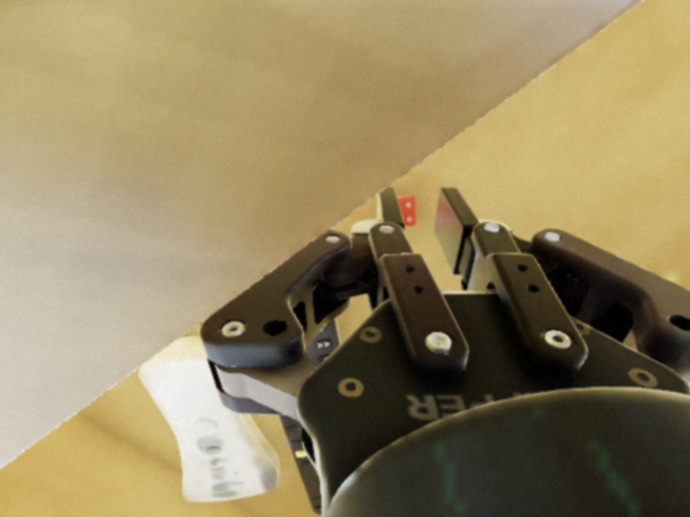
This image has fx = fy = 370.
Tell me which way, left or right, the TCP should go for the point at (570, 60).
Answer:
Right
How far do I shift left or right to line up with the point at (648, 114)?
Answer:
Right: 12.2 centimeters
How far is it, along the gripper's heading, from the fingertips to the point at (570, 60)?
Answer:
4.3 centimeters
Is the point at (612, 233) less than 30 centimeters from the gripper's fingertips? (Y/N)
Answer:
Y
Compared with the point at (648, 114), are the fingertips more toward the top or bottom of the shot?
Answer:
Bottom
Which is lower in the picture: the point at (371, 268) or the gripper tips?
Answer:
The point at (371, 268)
